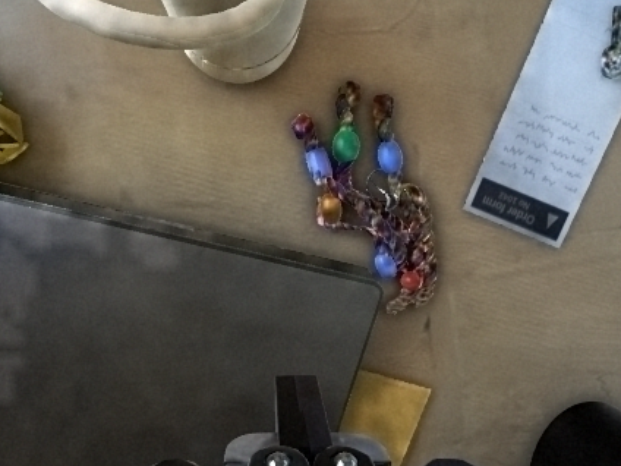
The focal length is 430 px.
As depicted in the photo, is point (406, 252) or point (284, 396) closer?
point (284, 396)

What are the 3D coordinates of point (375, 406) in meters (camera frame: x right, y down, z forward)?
(0.053, 0.152, 0.373)

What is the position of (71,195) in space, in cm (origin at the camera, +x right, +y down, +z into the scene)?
(-19.3, -2.9, 32.1)

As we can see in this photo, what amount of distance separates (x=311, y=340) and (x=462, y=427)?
17.9 cm

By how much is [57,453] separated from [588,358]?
46.0 cm

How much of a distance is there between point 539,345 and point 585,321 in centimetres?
4.4

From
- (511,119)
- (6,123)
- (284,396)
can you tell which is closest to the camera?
(284,396)

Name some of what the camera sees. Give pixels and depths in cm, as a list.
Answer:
- patterned key (618, 60): 36.8 cm
- white paper slip (527, 175): 37.2 cm

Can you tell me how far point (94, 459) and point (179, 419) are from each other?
8.0cm

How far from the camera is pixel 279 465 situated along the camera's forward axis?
78mm

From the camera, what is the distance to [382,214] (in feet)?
1.153

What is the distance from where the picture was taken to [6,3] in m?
0.300

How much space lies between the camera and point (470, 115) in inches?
14.26

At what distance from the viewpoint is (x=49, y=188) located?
1.044ft

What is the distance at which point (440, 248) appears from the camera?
371 mm

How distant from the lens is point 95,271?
11.39 inches

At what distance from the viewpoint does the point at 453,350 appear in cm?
38.3
